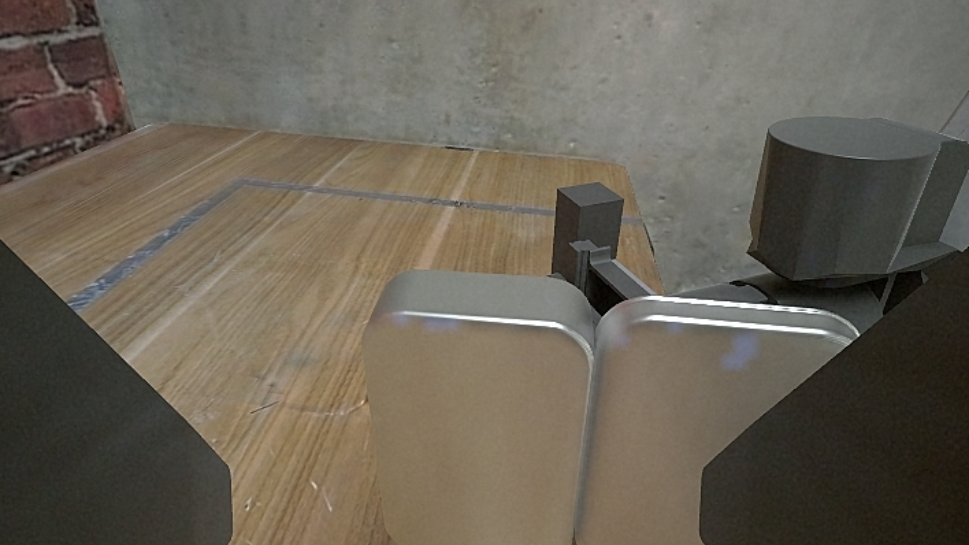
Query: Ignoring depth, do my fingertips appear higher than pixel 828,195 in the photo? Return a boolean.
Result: False.
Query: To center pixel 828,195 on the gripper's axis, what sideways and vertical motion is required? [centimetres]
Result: Aligning the claw with pixel 828,195 in the gripper frame takes 13.9 cm to the right and 5.1 cm up.
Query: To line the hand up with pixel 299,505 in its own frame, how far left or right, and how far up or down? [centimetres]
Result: Aligning the claw with pixel 299,505 in the gripper's own frame takes 8.0 cm to the left and 11.0 cm down.
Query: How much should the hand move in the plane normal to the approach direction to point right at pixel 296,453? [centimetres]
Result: You'd move 9.0 cm to the left and 9.5 cm down.
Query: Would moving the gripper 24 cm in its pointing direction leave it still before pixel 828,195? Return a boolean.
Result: False
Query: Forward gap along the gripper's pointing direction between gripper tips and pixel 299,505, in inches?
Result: Something like 8.2 in.
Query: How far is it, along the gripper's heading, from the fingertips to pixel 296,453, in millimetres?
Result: About 243 mm along the axis.
